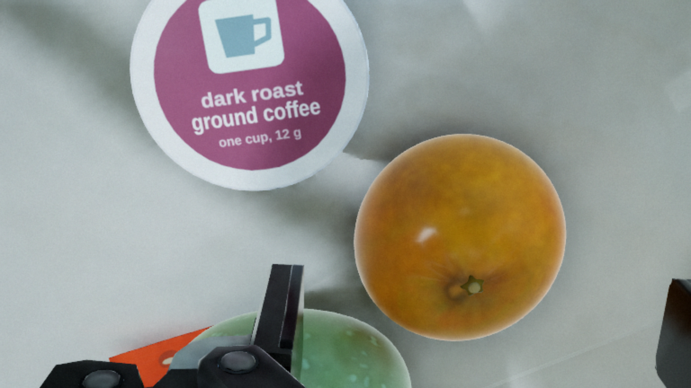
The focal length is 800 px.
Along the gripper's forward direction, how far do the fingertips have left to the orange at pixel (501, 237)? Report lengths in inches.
0.5 in
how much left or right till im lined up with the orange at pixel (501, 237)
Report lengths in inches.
right by 0.3 in
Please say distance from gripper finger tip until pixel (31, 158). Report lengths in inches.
5.1 in
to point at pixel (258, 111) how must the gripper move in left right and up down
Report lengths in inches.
left by 1.8 in, up by 1.5 in
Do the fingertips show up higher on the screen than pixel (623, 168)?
no
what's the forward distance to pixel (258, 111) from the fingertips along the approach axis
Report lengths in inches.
0.5 in
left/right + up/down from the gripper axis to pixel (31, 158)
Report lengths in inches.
left by 4.5 in, up by 0.6 in
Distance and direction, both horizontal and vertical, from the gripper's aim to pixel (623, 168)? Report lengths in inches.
right by 1.9 in, up by 0.5 in
